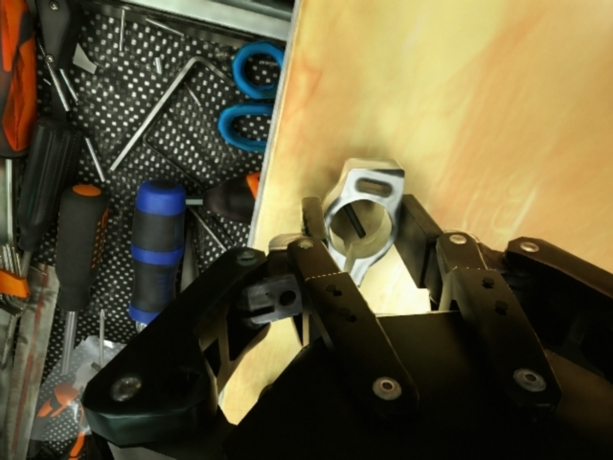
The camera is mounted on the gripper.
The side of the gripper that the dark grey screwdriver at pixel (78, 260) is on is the left.
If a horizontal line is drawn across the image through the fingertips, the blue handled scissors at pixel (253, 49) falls above it.
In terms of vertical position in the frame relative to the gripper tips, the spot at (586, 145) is further up.
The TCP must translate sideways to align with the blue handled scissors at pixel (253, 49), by 5 cm to the left.
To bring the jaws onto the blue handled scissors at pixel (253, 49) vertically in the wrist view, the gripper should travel 6 cm up.
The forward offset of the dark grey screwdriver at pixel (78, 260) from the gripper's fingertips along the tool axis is 10 cm.
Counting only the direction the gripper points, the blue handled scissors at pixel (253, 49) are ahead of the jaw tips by 12 cm.
